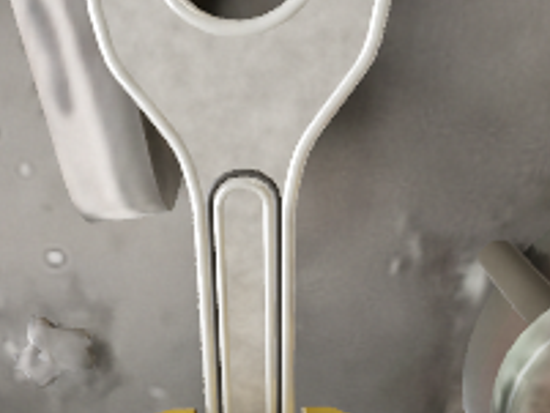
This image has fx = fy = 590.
Q1. From where this photo was taken, how far away is the silver open end wrench at <310, 47>?
A1. 6.9 centimetres

Q2. What's the depth to the spot at pixel <244, 315>?
A2. 8.0 centimetres

Q3. Say which is more distant from the camera: the spot at pixel <69, 39> or the spot at pixel <524, 15>.
A3. the spot at pixel <524, 15>

